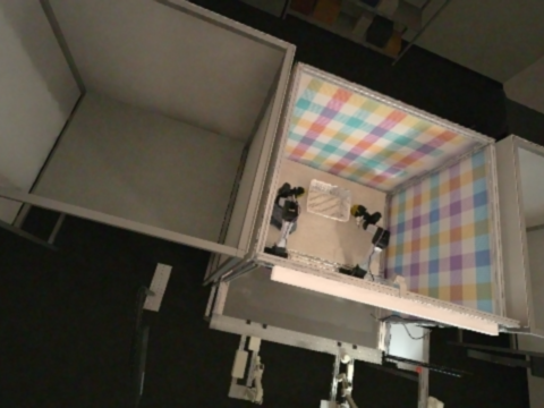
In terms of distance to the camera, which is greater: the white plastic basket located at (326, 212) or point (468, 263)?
The white plastic basket located at (326, 212).
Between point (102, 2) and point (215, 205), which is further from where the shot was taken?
Point (215, 205).
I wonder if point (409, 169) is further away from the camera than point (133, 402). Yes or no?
Yes.
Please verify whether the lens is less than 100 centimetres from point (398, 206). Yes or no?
No.
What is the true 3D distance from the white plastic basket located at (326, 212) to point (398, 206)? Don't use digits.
Sixty-two centimetres.
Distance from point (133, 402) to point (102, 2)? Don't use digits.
One hundred seventy-six centimetres.
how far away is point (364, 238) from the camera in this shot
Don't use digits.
Two hundred forty-six centimetres.
